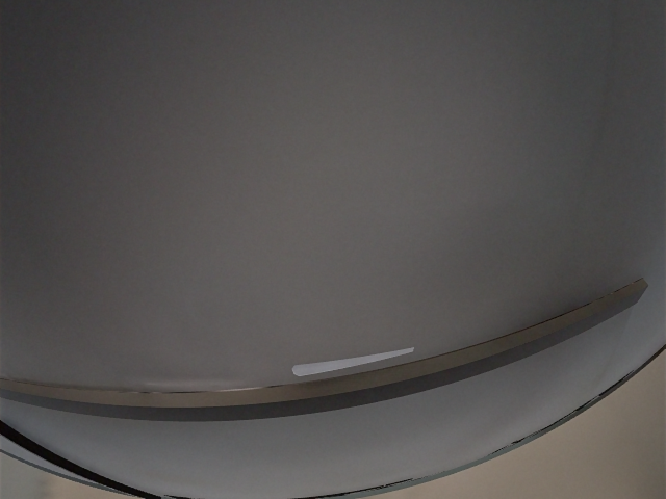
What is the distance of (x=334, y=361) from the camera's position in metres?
0.153

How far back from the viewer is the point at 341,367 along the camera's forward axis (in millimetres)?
158

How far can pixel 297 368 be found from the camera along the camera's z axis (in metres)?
0.152

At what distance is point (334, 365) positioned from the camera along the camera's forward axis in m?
0.155

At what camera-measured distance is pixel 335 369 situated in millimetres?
159

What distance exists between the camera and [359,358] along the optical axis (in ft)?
0.508

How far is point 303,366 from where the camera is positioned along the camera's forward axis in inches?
5.99

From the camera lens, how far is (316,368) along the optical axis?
0.154 meters

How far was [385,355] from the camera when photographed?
0.157 m
